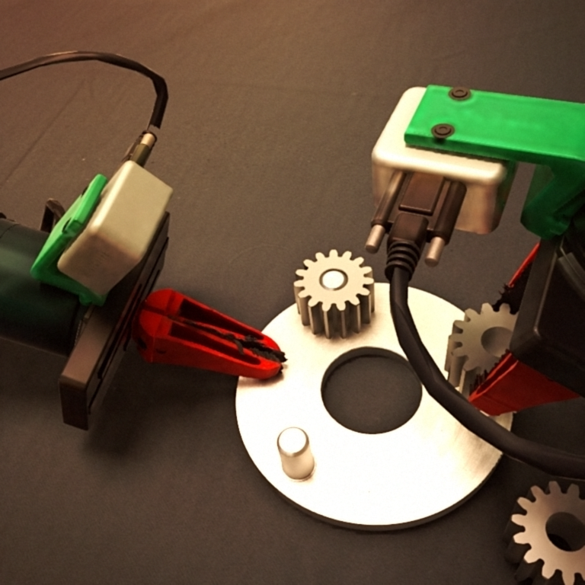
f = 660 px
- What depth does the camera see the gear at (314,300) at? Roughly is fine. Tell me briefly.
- It's roughly 34 cm from the lens.
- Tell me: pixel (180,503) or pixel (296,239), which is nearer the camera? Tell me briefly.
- I'd say pixel (180,503).
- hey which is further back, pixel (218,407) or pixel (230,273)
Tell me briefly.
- Pixel (230,273) is farther.
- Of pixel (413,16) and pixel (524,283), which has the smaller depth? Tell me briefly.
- Pixel (524,283).
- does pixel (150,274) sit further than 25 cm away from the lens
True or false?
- True
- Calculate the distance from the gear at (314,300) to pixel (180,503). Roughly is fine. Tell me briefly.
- Best guess: 12 cm.
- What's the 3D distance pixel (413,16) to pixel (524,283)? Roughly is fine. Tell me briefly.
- I'd say 37 cm.
